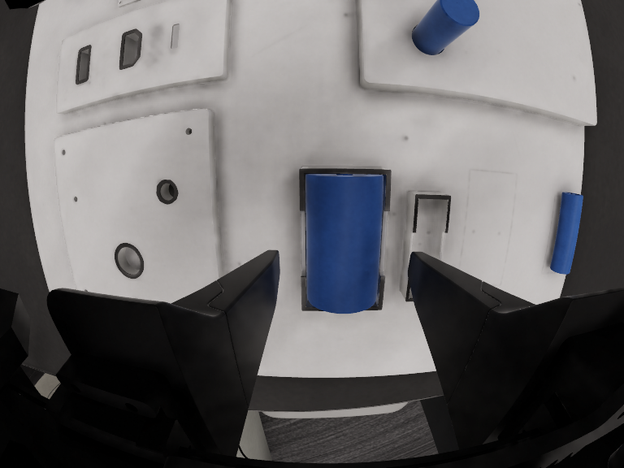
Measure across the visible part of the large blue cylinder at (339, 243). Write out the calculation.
Actual size ≈ 3.1 cm
Endpoints: (306, 243), (380, 243)
Size in pixels = 380 - 306 = 74 px
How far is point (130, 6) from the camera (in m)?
0.115
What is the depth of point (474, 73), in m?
0.112
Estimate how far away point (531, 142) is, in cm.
13.1
